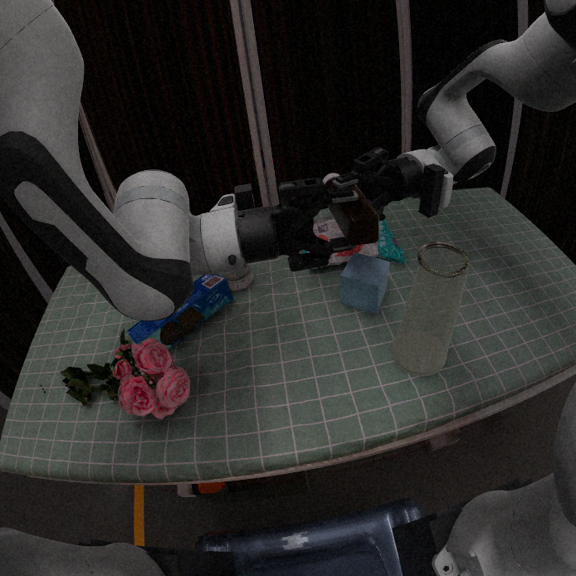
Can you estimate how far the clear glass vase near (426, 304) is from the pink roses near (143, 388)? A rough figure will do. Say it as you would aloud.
forty-one centimetres
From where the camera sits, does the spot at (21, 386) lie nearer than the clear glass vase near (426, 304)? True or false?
false
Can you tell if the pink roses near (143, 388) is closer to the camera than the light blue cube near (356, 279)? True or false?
true
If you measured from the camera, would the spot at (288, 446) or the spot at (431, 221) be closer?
the spot at (288, 446)
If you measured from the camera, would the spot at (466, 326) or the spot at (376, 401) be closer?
the spot at (376, 401)
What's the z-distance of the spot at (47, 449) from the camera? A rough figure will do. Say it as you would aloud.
forty-two centimetres
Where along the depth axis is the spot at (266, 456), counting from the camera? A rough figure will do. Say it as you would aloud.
forty-one centimetres
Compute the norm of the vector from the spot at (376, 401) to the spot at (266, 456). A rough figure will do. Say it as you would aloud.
eighteen centimetres
